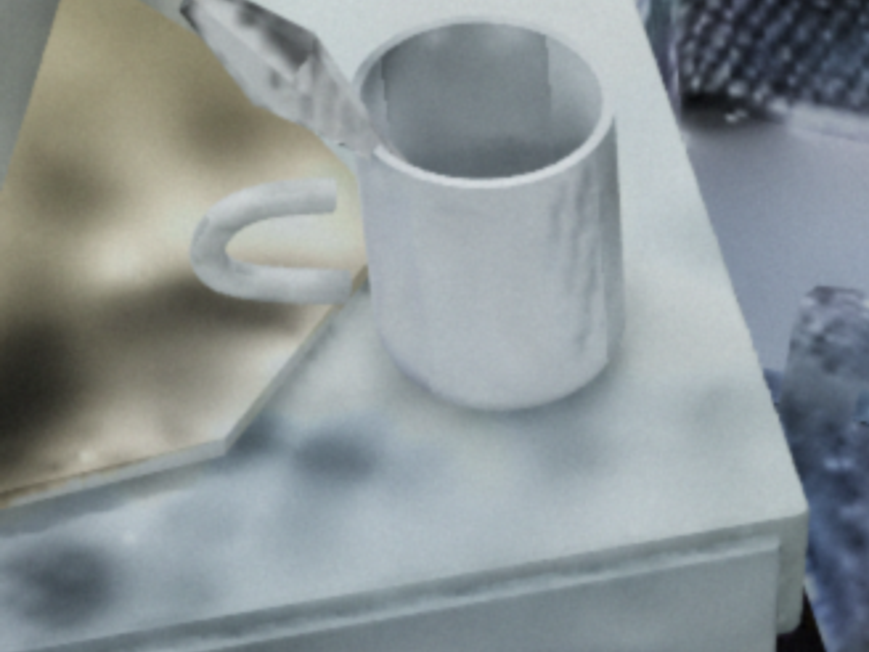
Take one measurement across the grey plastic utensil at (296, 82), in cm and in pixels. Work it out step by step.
True size ≈ 2.1 cm
Edge pixels: (280, 116), (319, 40)
Size in the image = √((319 − 280)² + (116 − 40)²) = 85 px
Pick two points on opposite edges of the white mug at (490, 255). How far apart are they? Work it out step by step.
True size ≈ 10.5 cm
Edge pixels: (477, 15), (499, 410)
Size in the image = √((499 − 477)² + (410 − 15)²) = 396 px
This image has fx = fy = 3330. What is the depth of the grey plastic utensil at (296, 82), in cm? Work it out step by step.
Depth = focal length × true size ÷ size in the image = 3330 × 2.1 ÷ 85 = 82.3 cm
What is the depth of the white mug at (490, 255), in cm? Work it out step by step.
Depth = focal length × true size ÷ size in the image = 3330 × 10.5 ÷ 396 = 88.3 cm
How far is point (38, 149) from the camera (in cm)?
94.4
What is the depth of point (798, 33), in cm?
167.5
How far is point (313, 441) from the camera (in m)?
0.883
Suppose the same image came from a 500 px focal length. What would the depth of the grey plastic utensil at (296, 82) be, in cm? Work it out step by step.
Depth = focal length × true size ÷ size in the image = 500 × 2.1 ÷ 85 = 12.4 cm
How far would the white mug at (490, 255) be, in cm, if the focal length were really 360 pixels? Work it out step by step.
Depth = focal length × true size ÷ size in the image = 360 × 10.5 ÷ 396 = 9.5 cm
